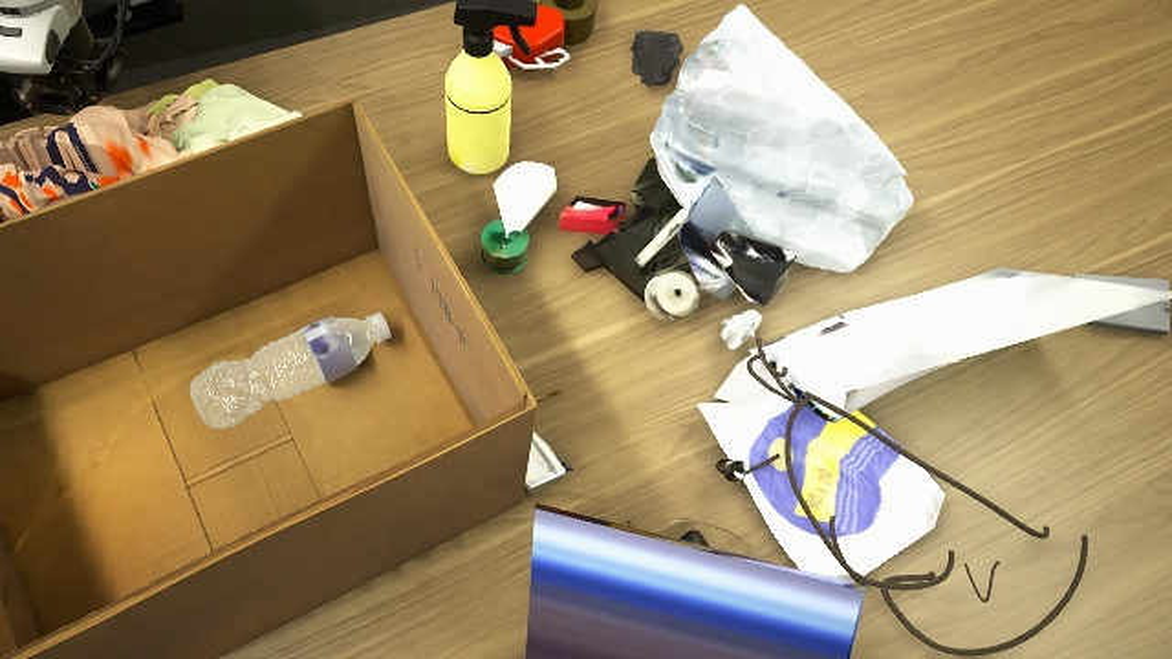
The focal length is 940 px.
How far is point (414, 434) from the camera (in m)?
0.999
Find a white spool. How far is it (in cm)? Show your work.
Position in the image: (678, 291)
Edges: (646, 306), (695, 285)
Size in the image = sqrt((695 - 646)**2 + (306 - 285)**2) = 53 px
True size ~ 6.1 cm
Depth = focal length * true size / size in the image = 940 * 6.1 / 53 = 108.2 cm
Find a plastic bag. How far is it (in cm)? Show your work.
Position in the image: (753, 92)
Edges: (684, 253), (836, 95)
Size in the image = sqrt((836 - 684)**2 + (253 - 95)**2) = 219 px
True size ~ 23.7 cm
Depth = focal length * true size / size in the image = 940 * 23.7 / 219 = 101.7 cm
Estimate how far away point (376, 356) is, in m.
1.038
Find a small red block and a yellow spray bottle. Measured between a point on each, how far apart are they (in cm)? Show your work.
Small red block: at (581, 220), depth ~ 112.7 cm
Yellow spray bottle: at (488, 152), depth ~ 113.8 cm
Difference across the image ~ 14.1 cm
Depth difference = 113.8 - 112.7 = 1.1 cm
Total distance = sqrt(difference across the image**2 + depth difference**2) = sqrt(14.1**2 + 1.1**2) = 14.1 cm
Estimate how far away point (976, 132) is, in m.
1.293
